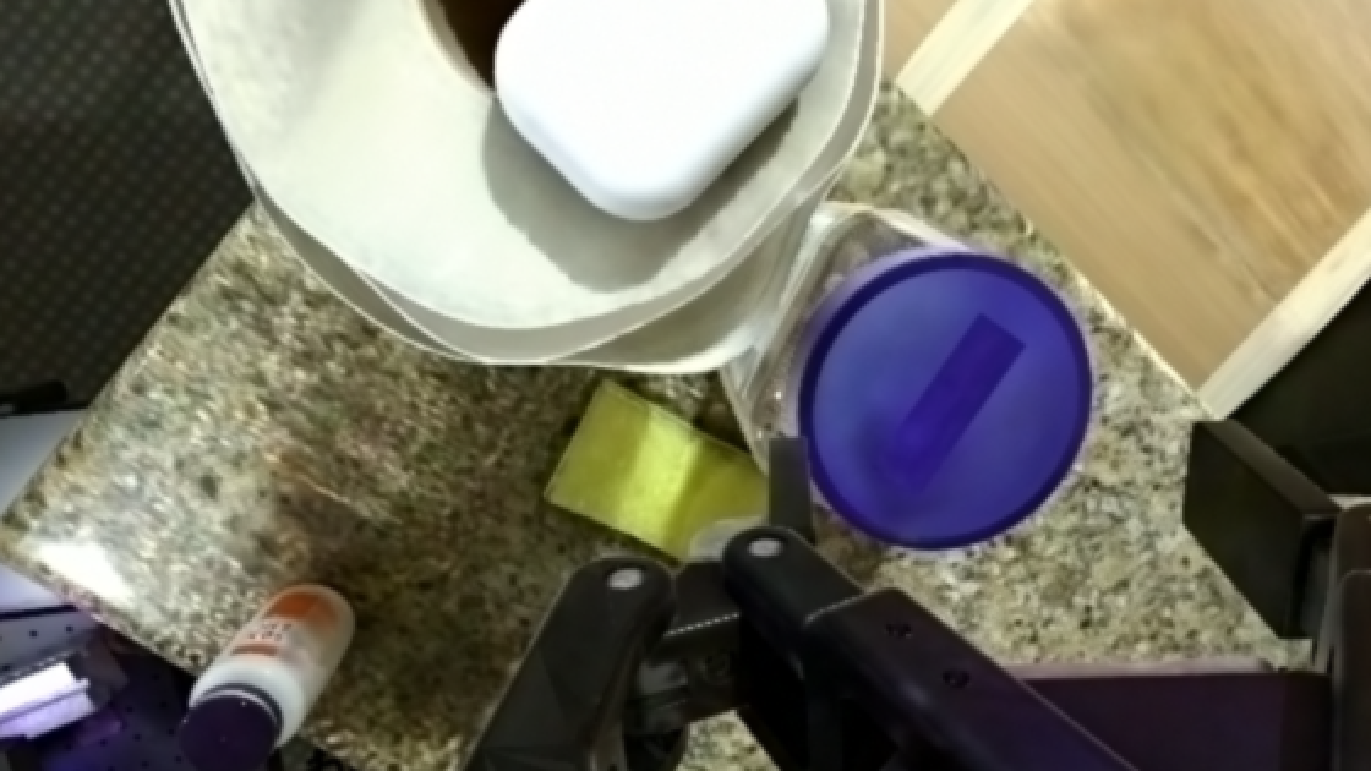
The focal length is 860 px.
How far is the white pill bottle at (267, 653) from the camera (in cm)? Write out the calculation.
Physical size ≈ 4.8 cm
Opposite edges: (237, 633), (322, 690)
Size in pixels = √((322 − 237)² + (690 − 633)²) = 102 px
Depth = focal length × physical size ÷ size in pixels = 860 × 4.8 ÷ 102 = 40.5 cm
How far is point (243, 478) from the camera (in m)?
0.450
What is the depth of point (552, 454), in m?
0.473
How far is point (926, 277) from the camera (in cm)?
30.3
